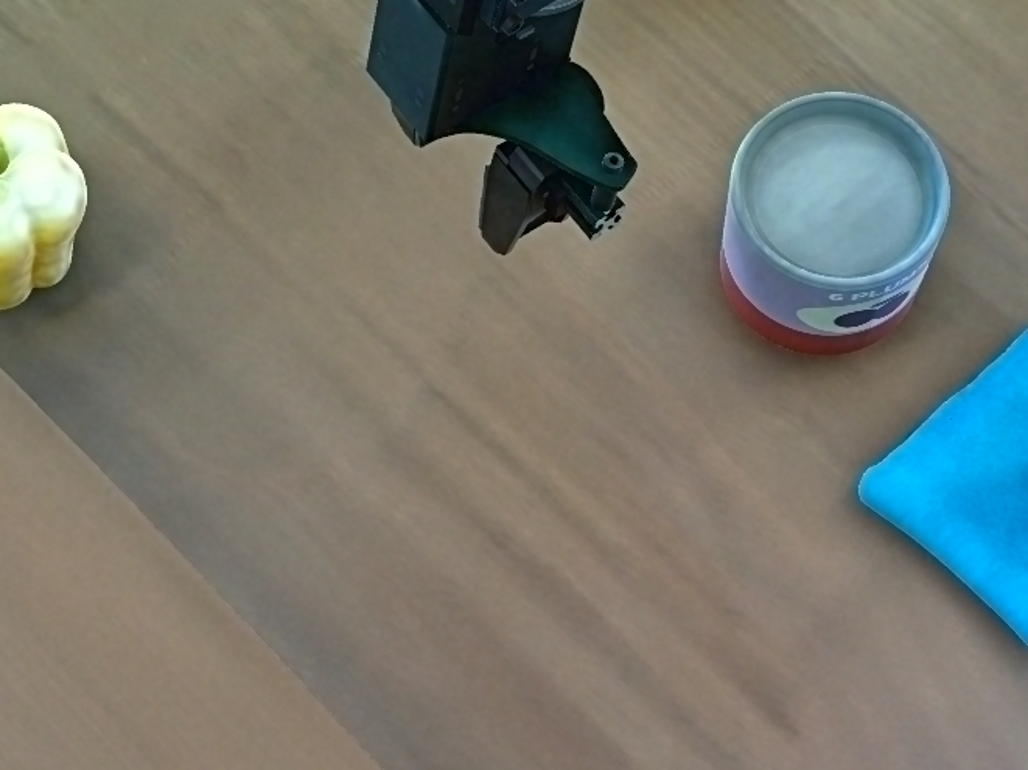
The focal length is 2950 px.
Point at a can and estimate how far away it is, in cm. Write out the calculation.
Position in the image: (831, 209)
Edge pixels: (818, 355), (853, 93)
Apparent size = sqrt((853 - 818)^2 + (355 - 93)^2) = 264 px
True size: about 8.3 cm
Depth = focal length * true size / apparent size = 2950 * 8.3 / 264 = 92.7 cm
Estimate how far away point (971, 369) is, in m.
0.927
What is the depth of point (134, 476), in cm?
91.3
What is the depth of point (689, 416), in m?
0.921
